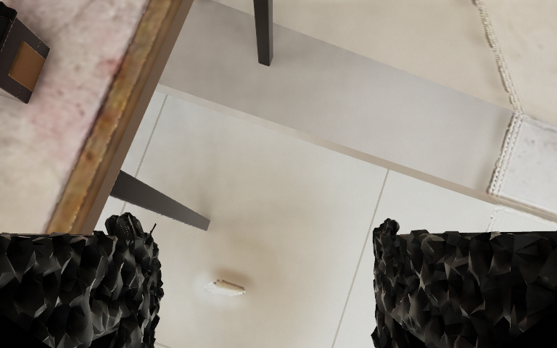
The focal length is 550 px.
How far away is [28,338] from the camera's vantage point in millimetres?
16

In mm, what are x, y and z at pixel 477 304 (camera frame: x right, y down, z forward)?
(18, 12, 50)

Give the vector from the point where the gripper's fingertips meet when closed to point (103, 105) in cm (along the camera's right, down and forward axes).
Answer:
(-7.7, -4.8, 15.2)

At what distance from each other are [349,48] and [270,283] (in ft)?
1.322

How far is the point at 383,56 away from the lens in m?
0.870

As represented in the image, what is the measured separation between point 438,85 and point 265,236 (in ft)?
1.231

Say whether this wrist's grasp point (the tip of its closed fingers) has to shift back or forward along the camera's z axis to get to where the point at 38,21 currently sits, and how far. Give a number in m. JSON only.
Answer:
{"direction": "forward", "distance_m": 0.157}

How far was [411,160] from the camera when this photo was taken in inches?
34.39

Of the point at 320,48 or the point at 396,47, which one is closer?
the point at 396,47

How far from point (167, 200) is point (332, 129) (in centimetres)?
39.6

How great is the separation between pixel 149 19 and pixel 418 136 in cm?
68.6

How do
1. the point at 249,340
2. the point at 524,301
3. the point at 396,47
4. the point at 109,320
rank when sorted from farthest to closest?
the point at 249,340
the point at 396,47
the point at 109,320
the point at 524,301

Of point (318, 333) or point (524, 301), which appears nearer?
point (524, 301)

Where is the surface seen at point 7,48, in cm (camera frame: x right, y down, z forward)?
(-10.8, -5.0, 21.9)

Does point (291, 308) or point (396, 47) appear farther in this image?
point (291, 308)

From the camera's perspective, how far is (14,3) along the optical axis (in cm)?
25.5

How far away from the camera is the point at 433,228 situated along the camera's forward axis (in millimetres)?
918

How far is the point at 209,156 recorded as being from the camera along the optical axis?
93.3 cm

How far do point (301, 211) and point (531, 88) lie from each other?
0.395 meters

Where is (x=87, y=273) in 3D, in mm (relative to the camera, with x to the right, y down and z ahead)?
(-22, 12, 64)

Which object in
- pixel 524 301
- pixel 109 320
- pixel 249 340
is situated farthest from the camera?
pixel 249 340

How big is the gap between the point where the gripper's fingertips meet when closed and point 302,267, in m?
0.822

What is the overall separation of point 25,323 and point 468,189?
0.893 m

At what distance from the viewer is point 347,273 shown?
906mm

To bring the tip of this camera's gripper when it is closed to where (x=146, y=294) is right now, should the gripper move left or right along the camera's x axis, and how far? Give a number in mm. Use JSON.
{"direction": "left", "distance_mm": 19}

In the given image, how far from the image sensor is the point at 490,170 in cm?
87.2

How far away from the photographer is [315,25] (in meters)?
0.850
